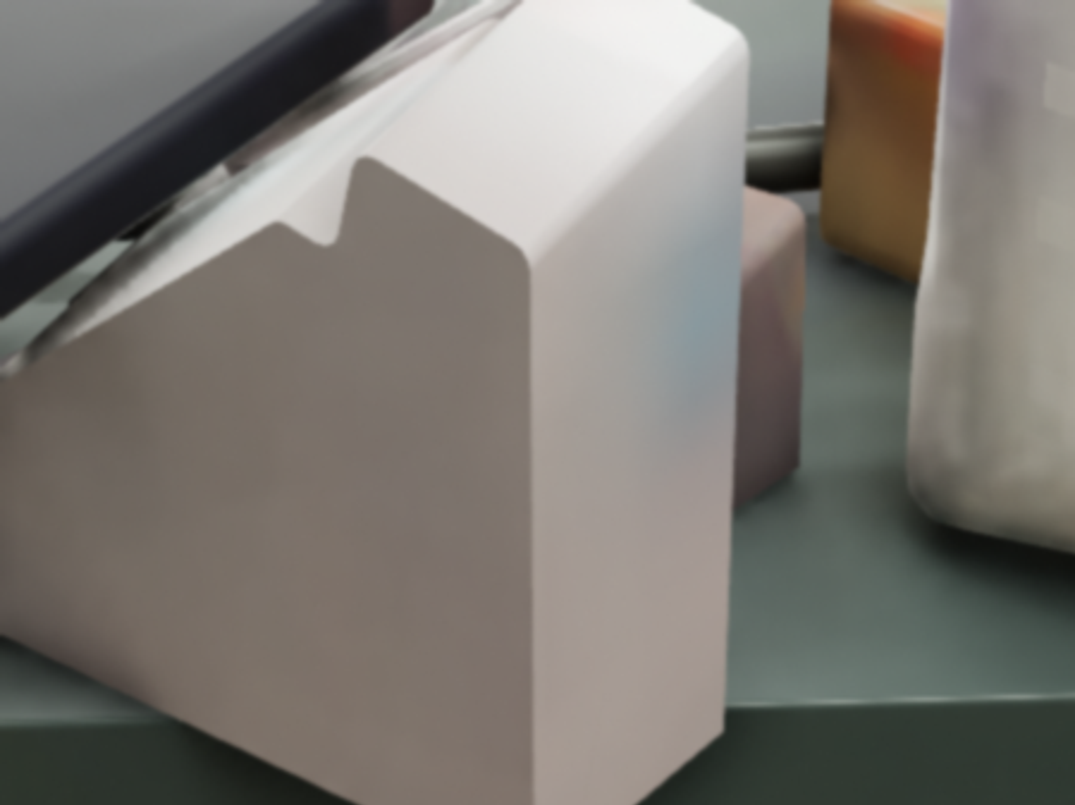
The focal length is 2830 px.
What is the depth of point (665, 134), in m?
0.304
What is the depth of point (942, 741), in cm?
37.5
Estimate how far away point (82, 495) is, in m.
0.352
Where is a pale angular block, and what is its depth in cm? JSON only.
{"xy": [526, 483], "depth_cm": 30.6}
